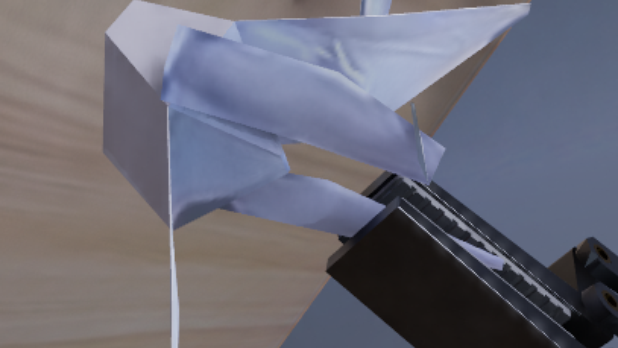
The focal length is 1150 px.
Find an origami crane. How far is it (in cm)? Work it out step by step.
Position in the image: (275, 79)
Endpoints: (105, 50), (328, 232)
Size in the image = sqrt((328 - 105)^2 + (232 - 50)^2) = 288 px
Physical size ≈ 6.5 cm
Depth = focal length * physical size / size in the image = 1150 * 6.5 / 288 = 26.0 cm
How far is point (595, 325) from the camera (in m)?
0.27
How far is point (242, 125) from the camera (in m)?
0.24
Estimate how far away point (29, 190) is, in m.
0.51
